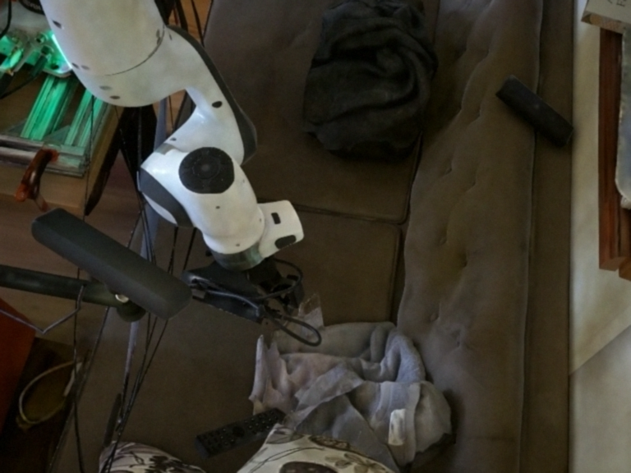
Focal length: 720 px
Let me know the depth of the dark grey blanket near 362,112. In feet, please. 5.0 feet
Give an estimate of the distance between the spot at 158,374 and the black remote near 241,432. In feet, please. 0.8 feet
Estimate the camera's range to the black remote near 241,432. In feet, please. 4.0 feet
How far apart are the spot at 58,258 and the dark grey blanket near 362,112 in real space, point to point, in feet? 3.2 feet
If you stretched a string from the spot at 62,351 straight to the spot at 60,141, how long would it be, in feet? 1.9 feet
What is the distance between the camera and the spot at 60,141, in feet? 3.8 feet
What is the distance between the camera and the spot at 181,163, in feet? 2.9 feet
Can you estimate how far the spot at 63,180 is from the spot at 404,149, in feet? 2.4 feet
